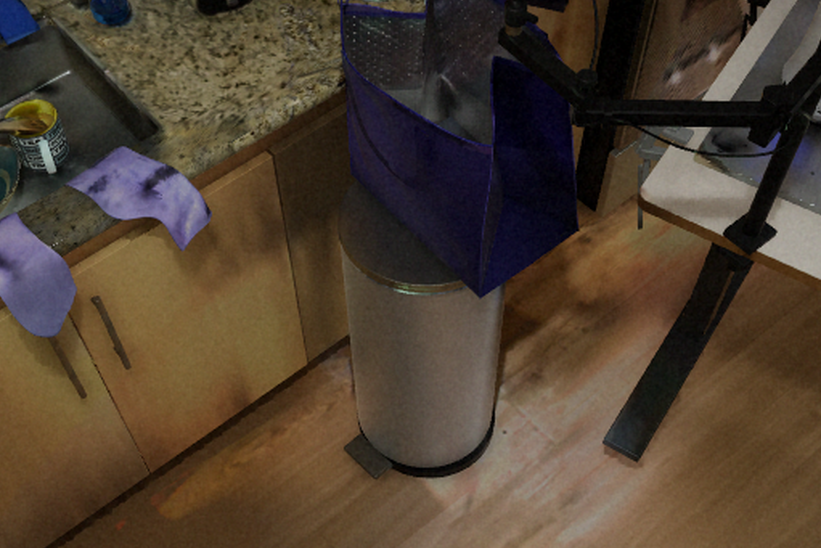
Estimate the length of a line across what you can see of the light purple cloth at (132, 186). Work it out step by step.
Actual span ≈ 18.9 cm
Opposite edges: (90, 165), (207, 224)
Apparent span = √((207 − 90)² + (224 − 165)²) = 131 px
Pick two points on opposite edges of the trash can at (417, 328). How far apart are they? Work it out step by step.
Actual span ≈ 27.6 cm
Opposite edges: (348, 330), (500, 326)
Apparent span = √((500 − 348)² + (330 − 326)²) = 152 px
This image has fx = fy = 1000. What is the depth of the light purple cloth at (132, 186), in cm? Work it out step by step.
Distance from the camera = focal length × actual span / apparent span = 1000 × 18.9 / 131 = 144.3 cm
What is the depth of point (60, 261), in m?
1.393
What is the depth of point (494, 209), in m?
1.479
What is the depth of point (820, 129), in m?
1.504
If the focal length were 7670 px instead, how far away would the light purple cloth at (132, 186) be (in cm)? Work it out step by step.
Distance from the camera = focal length × actual span / apparent span = 7670 × 18.9 / 131 = 1106.6 cm
